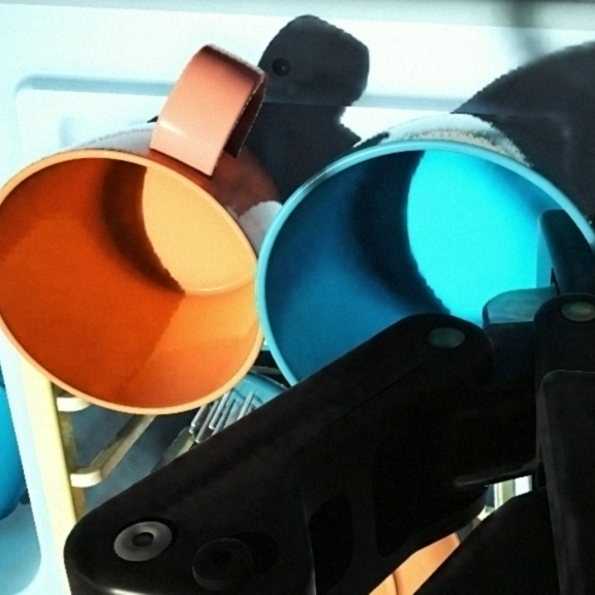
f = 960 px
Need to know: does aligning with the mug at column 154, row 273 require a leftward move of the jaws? yes
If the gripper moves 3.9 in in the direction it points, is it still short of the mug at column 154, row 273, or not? no
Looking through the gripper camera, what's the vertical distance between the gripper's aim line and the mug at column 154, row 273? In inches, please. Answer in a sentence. The up/down offset of the mug at column 154, row 273 from the tool axis, in the tool frame, is 1.1 in down.
